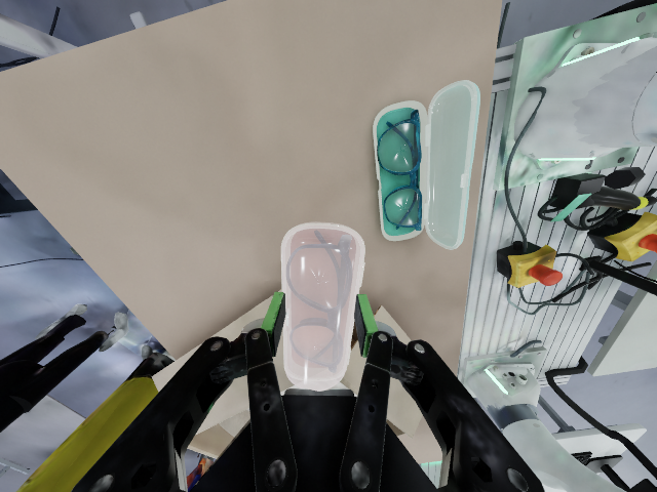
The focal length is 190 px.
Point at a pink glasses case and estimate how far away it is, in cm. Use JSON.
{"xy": [318, 306], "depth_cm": 13.9}
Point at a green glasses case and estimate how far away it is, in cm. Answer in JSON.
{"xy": [452, 103], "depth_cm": 19.3}
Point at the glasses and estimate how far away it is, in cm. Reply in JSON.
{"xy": [403, 198], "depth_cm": 24.6}
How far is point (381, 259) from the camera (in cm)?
31.1
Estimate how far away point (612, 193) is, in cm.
37.5
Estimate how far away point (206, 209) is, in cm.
26.7
